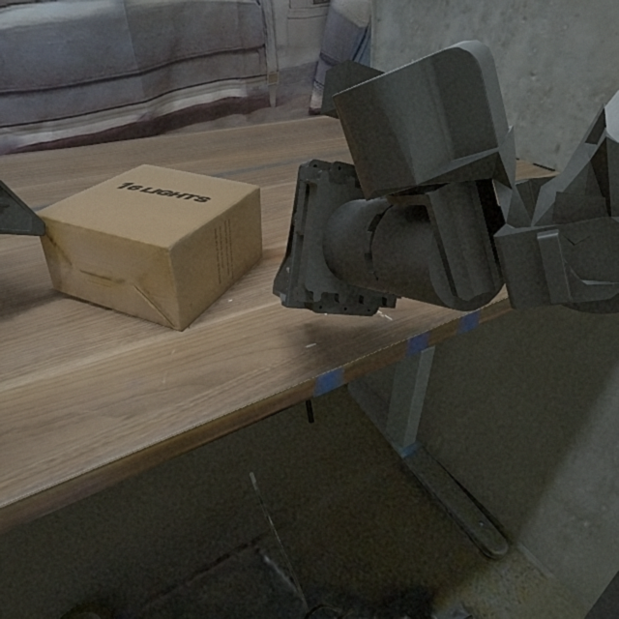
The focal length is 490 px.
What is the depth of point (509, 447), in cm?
114.8
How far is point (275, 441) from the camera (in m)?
1.45
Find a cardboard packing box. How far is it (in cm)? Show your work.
Location: (191, 235)
Opposite edges: (45, 225), (254, 265)
Apparent span = √((254 − 45)² + (265 − 225)²) = 213 px
True span ≈ 19.9 cm
Distance from the camera = focal length × true span ÷ apparent span = 490 × 19.9 ÷ 213 = 45.8 cm
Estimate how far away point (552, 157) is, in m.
0.86
